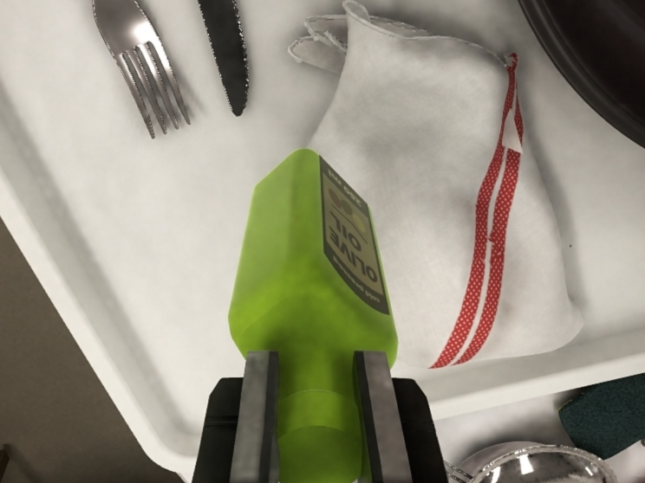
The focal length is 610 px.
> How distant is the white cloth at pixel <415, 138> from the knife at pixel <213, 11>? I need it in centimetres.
10.6
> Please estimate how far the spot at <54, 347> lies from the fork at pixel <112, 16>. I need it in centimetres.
113.5
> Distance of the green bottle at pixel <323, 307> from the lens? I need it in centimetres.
13.7
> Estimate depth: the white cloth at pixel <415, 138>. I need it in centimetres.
26.2
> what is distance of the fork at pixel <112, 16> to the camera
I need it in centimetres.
27.1
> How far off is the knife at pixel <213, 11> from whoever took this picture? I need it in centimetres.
27.2
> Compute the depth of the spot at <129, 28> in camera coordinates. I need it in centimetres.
27.5
